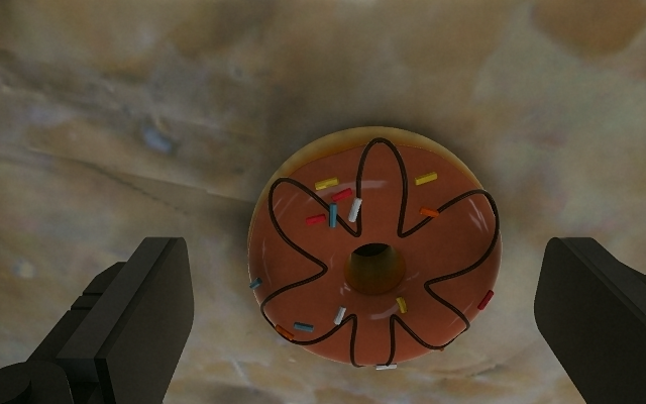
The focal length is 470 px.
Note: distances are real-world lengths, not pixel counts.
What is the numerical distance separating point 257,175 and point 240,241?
1.9cm

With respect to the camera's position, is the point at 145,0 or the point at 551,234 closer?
the point at 145,0

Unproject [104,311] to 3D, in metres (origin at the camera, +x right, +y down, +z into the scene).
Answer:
(-0.033, 0.016, 0.071)

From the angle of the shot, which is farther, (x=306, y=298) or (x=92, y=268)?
(x=92, y=268)

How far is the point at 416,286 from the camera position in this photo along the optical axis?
0.323ft

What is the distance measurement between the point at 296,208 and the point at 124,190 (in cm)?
4.8

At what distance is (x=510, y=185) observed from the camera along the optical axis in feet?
0.371

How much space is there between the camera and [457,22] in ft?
0.323

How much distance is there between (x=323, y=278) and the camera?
9.7 cm

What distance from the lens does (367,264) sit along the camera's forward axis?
110 millimetres

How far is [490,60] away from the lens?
0.333ft

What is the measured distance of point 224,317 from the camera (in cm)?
12.8

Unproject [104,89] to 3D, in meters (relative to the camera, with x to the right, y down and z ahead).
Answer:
(-0.048, -0.025, 0.104)

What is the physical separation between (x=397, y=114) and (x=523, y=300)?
6.2cm

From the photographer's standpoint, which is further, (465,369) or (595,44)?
(465,369)

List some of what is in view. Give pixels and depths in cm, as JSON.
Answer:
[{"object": "orange mini donut", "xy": [412, 298], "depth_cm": 9.9}]

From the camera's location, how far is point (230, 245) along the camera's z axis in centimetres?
12.0

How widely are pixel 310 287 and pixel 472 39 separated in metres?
0.062
